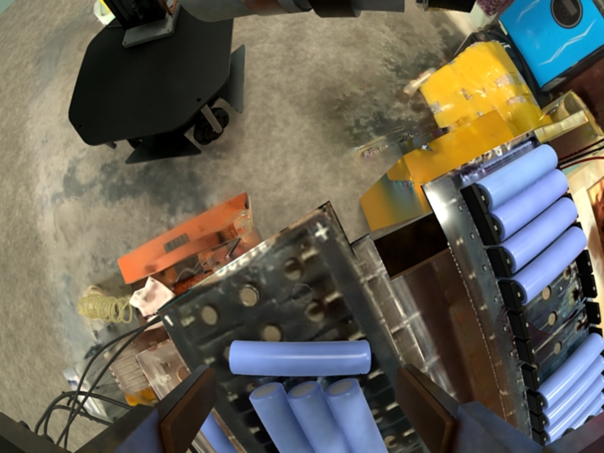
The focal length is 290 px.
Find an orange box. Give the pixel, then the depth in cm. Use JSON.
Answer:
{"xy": [154, 255], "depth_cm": 60.8}

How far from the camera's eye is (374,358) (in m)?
0.14

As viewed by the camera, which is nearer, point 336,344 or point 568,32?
point 336,344

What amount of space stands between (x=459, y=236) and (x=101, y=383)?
0.64 m

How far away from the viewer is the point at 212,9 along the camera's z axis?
0.392 feet

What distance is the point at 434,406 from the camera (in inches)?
2.74

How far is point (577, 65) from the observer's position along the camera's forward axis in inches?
19.98

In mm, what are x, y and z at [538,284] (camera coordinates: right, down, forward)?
(128, 31, 119)

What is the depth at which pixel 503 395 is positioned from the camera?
0.13 m

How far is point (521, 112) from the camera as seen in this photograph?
618 millimetres

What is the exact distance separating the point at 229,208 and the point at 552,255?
1.891 feet

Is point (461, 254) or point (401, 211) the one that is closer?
point (461, 254)

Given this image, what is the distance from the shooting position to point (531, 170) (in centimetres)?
12.5

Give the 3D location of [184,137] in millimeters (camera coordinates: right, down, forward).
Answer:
(-358, -272, 811)

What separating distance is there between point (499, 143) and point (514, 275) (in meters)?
0.48

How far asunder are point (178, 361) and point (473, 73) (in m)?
0.89

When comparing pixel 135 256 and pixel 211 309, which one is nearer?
pixel 211 309

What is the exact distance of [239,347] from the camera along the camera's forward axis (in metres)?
0.13
